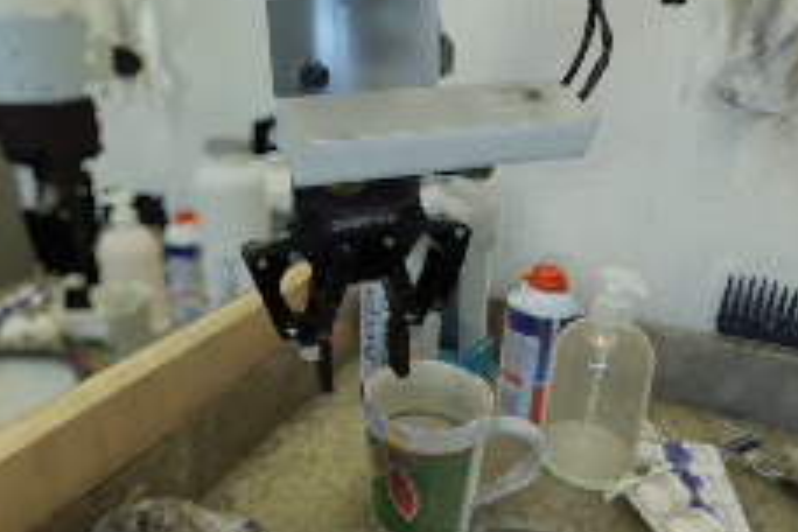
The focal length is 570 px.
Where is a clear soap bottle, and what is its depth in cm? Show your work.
Location: (603, 411)
Endpoints: (578, 486), (610, 329)
Apparent size = √((610 − 578)² + (486 − 329)²) = 160 px
Actual size ≈ 13.2 cm
Depth = focal length × actual size / apparent size = 570 × 13.2 / 160 = 47.0 cm
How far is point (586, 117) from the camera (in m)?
0.239
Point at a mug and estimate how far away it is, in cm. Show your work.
Location: (435, 502)
Endpoints: (368, 458), (545, 443)
Apparent size = √((545 − 368)² + (458 − 443)²) = 178 px
Actual size ≈ 11.9 cm
Depth = focal length × actual size / apparent size = 570 × 11.9 / 178 = 38.1 cm
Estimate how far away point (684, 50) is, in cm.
49.3
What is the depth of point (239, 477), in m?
0.480
